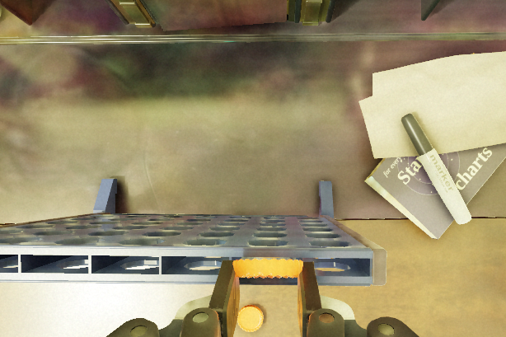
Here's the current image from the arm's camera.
wrist camera vertical offset from the gripper's centerline to the cream rectangular sheet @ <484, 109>
Measure in inches. A rough figure will do. Number only. Use signs: + is down.
-2
The cream rectangular sheet sits on which side of the fingers, left or right?
right
What forward advance puts the fingertips level with the blue rack @ <269, 236> in inches? A rough figure will do. Number only.
3
25 inches forward along the gripper axis — would that still leave it short of the cream rectangular sheet? Yes or no?
no
Would the gripper have to move left or right to meet the marker @ <448, 198>?
right
